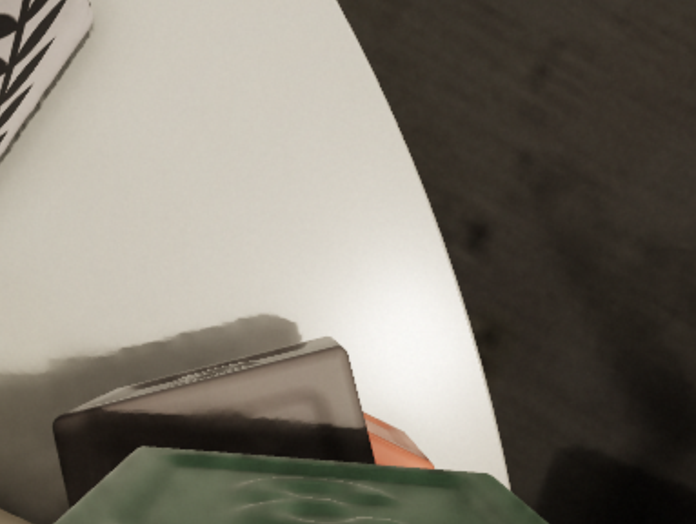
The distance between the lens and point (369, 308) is 27 centimetres.
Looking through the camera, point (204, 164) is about 26 centimetres away.
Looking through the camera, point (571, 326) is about 99 centimetres away.
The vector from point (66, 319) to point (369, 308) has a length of 9 centimetres.
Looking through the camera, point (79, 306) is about 26 centimetres away.
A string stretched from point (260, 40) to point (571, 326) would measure 78 centimetres.
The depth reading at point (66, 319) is 26 centimetres.
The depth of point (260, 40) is 27 centimetres.
